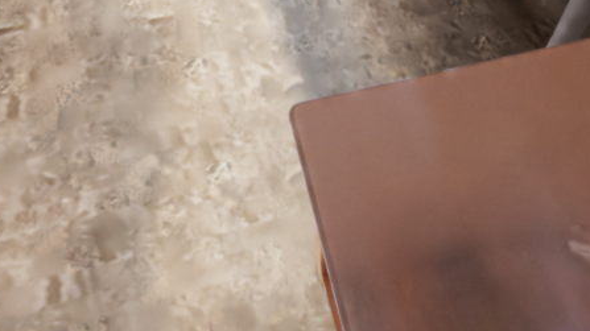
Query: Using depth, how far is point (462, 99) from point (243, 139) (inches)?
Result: about 25.1 inches
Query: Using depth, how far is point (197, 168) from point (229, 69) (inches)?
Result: about 10.3 inches
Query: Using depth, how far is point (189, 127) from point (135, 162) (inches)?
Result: about 5.2 inches
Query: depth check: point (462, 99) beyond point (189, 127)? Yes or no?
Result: no
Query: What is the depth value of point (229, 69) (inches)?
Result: about 49.8 inches
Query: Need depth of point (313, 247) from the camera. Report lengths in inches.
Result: about 41.1 inches
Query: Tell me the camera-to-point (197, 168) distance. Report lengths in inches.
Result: about 45.0 inches
